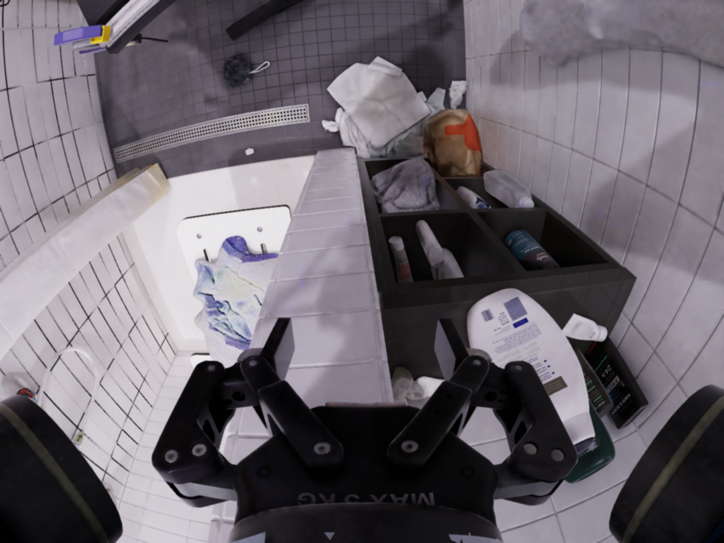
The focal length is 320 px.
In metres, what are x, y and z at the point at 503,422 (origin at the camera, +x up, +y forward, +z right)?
(-0.067, 0.119, 0.063)

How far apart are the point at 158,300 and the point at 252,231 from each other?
1.038 meters

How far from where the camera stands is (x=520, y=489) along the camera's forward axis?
7.7cm

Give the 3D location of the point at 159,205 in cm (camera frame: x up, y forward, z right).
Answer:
(30.0, 120.0, -91.4)

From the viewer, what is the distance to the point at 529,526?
0.287 m

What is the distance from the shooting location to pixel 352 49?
946 mm

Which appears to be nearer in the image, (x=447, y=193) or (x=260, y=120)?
(x=447, y=193)

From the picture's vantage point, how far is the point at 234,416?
0.236 metres

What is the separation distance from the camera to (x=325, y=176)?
0.816 m

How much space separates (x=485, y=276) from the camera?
1.434ft

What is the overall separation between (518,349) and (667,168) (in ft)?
1.222

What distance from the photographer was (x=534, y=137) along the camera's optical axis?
0.668m

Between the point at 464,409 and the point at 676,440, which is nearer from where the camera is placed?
the point at 676,440

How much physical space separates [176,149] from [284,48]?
592 millimetres

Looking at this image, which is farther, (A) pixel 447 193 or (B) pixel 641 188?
(A) pixel 447 193

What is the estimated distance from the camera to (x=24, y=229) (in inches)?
23.47

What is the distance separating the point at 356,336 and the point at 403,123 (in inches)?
38.10
